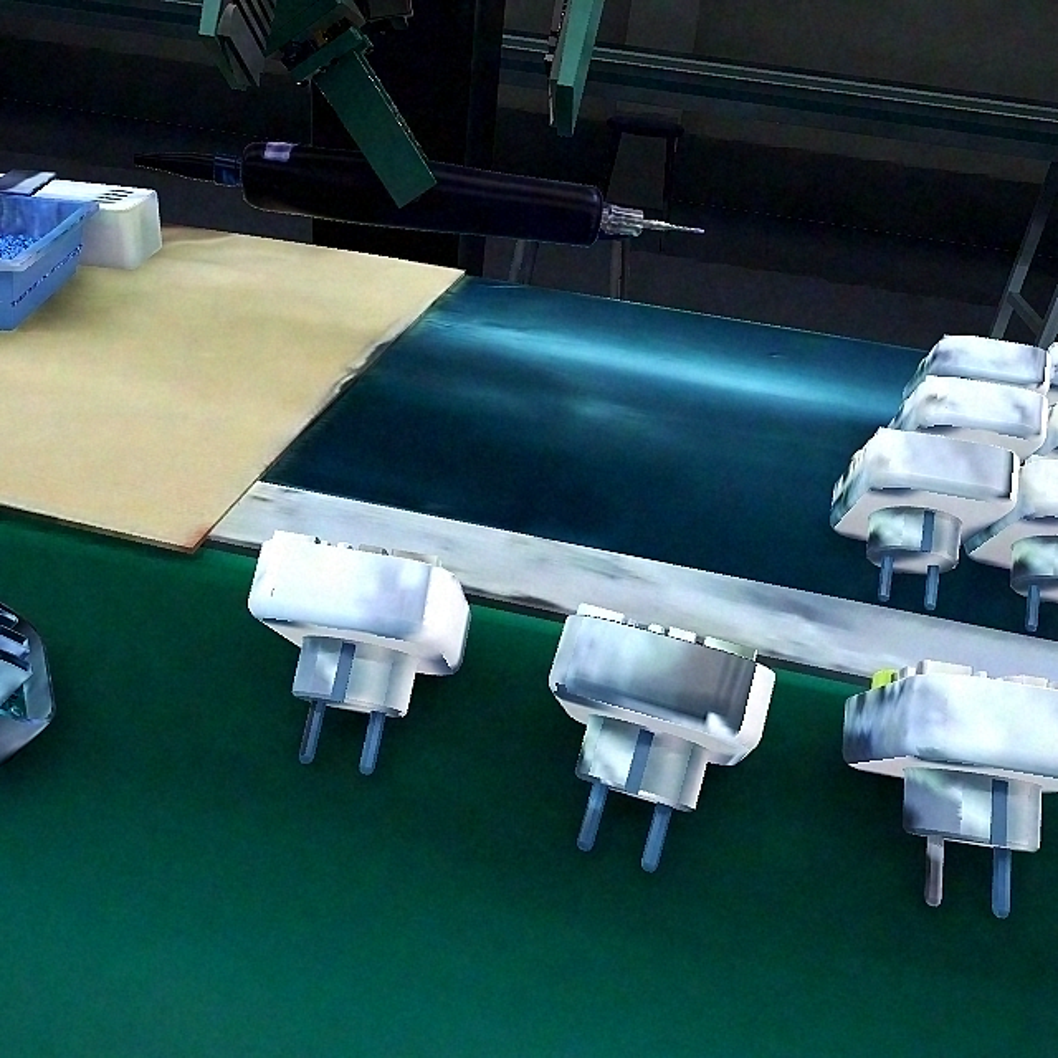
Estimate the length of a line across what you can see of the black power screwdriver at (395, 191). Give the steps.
Physical span ≈ 32.0 cm
Edge pixels: (133, 159), (703, 230)
Span in pixels = √((703 − 133)² + (230 − 159)²) = 574 px
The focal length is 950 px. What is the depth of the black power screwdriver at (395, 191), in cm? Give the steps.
Depth = focal length × physical span / span in pixels = 950 × 32.0 / 574 = 53.0 cm
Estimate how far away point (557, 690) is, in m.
0.25
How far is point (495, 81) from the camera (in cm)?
88.2
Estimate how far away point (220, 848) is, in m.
0.26
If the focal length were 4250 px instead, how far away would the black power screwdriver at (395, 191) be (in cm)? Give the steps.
Depth = focal length × physical span / span in pixels = 4250 × 32.0 / 574 = 236.9 cm
